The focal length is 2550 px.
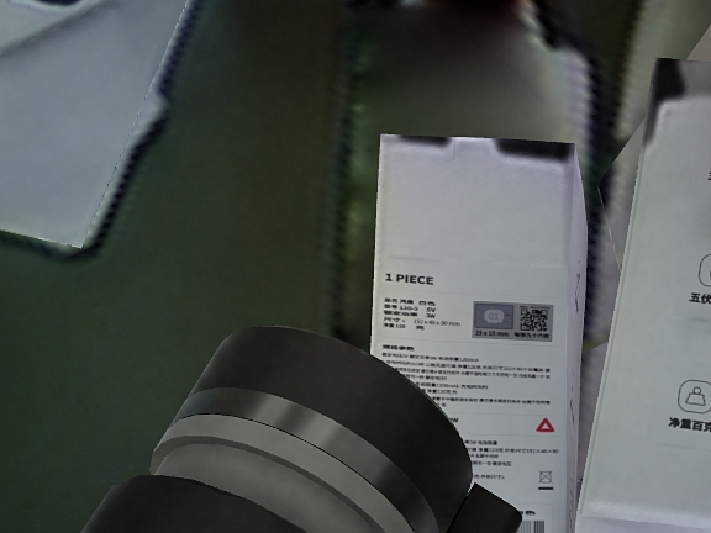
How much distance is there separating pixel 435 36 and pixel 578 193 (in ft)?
0.400

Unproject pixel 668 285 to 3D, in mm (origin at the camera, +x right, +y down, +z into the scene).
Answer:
(101, 6, 821)

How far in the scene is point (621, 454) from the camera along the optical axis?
778 millimetres

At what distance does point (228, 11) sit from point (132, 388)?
0.170 metres

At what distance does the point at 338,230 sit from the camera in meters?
0.933

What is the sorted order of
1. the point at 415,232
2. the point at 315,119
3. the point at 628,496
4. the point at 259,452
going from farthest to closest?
the point at 315,119 → the point at 415,232 → the point at 628,496 → the point at 259,452

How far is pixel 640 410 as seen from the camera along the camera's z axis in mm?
788

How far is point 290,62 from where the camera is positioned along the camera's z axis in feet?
3.199

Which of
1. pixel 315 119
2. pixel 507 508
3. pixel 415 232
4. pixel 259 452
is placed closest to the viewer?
pixel 259 452

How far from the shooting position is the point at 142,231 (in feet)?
3.073

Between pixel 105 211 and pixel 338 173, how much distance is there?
87 mm

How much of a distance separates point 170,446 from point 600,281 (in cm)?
45.7

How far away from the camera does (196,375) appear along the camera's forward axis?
90.3 cm

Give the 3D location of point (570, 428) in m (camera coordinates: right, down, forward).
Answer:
(0.071, 0.053, 0.839)

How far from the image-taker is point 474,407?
0.821 meters

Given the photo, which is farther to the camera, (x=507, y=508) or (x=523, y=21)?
(x=523, y=21)

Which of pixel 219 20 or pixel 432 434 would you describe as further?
pixel 219 20

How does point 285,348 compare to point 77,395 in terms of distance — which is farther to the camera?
point 77,395

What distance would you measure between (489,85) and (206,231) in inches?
4.83

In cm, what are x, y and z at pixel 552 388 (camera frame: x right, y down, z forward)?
(6.3, 3.9, 82.2)

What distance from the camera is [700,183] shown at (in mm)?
847

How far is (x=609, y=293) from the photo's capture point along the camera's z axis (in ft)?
3.000

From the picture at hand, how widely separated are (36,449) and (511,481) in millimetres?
182
